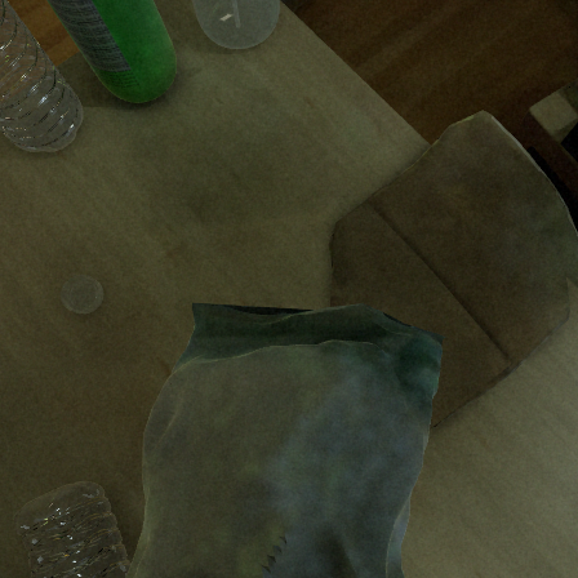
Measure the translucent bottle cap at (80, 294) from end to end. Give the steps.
Real size ≈ 3.3 cm
Edges: (60, 294), (103, 294)
Size in pixels = 103 - 60 = 43 px
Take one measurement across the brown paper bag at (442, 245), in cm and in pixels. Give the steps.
Real size ≈ 17.2 cm
Edges: (389, 180), (530, 354)
Size in pixels = sqrt((530 - 389)^2 + (354 - 180)^2) = 224 px
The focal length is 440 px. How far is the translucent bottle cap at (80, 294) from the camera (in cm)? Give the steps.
Depth = focal length * real size / size in pixels = 440 * 3.3 / 43 = 33.8 cm
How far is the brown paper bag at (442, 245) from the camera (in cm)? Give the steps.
Depth = focal length * real size / size in pixels = 440 * 17.2 / 224 = 33.8 cm
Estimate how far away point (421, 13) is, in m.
1.448
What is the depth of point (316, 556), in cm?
8.3
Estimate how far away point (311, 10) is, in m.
1.457
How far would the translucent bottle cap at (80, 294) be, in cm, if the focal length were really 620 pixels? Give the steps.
Depth = focal length * real size / size in pixels = 620 * 3.3 / 43 = 47.6 cm
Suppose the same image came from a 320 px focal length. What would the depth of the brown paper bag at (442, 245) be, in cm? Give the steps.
Depth = focal length * real size / size in pixels = 320 * 17.2 / 224 = 24.6 cm
